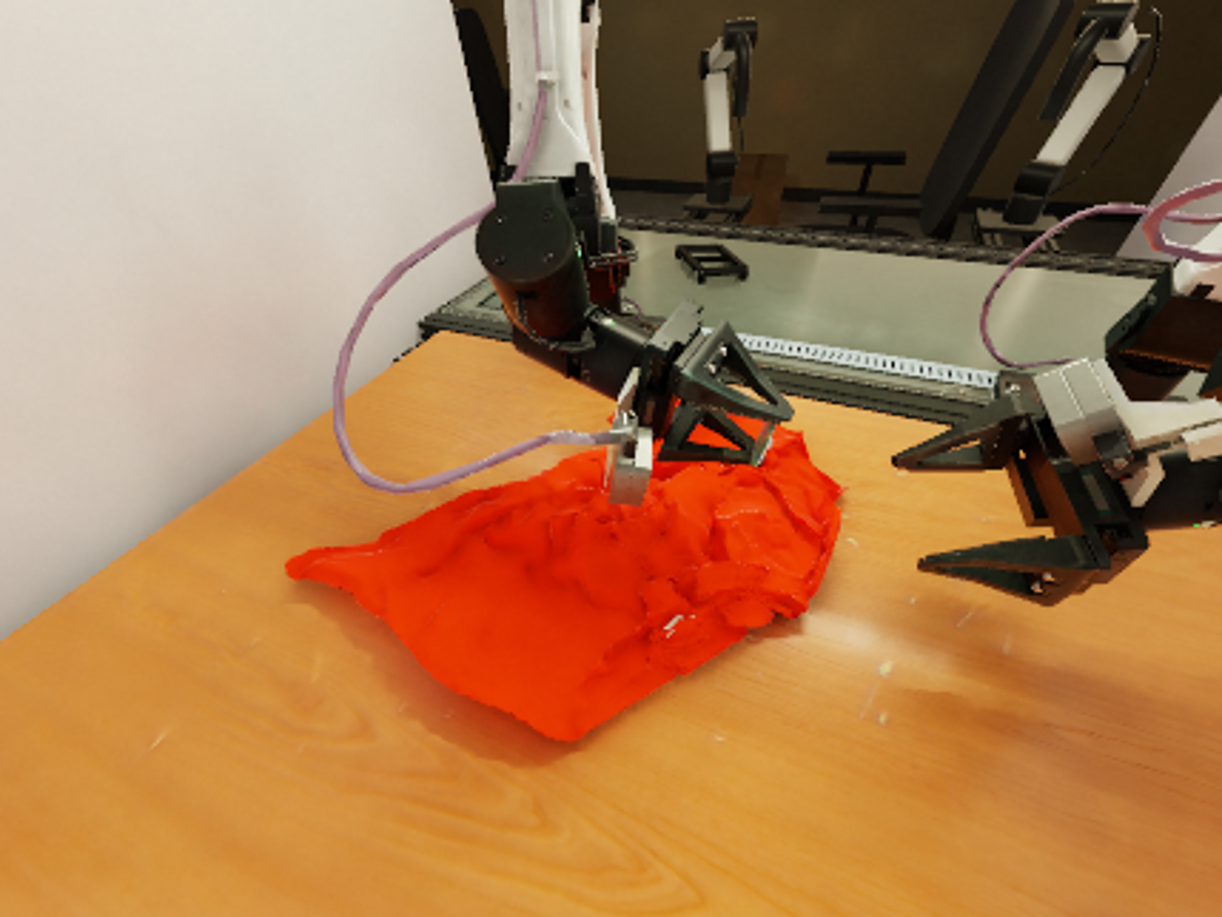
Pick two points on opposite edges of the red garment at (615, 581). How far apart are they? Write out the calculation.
Physical size ≈ 36.9 cm
Opposite edges: (416, 654), (836, 501)
Size in pixels = √((836 - 416)² + (654 - 501)²) = 447 px
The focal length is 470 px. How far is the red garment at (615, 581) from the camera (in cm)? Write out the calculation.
Depth = focal length · physical size / size in pixels = 470 · 36.9 / 447 = 38.8 cm
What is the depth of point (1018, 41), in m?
1.18
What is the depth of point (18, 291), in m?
0.39
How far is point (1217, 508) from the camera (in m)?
0.25
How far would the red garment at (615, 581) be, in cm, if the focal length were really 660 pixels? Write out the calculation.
Depth = focal length · physical size / size in pixels = 660 · 36.9 / 447 = 54.5 cm
